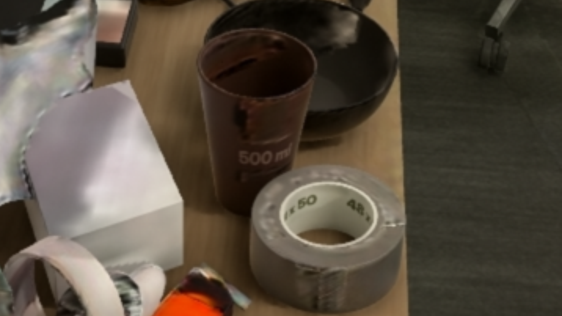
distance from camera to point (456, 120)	88.8 in
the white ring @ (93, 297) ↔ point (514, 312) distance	47.9 in
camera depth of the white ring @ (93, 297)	31.3 in
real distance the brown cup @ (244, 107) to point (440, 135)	53.5 in
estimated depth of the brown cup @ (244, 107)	35.3 in
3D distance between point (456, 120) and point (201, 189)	51.4 in
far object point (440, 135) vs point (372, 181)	point (440, 135)
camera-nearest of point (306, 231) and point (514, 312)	point (306, 231)
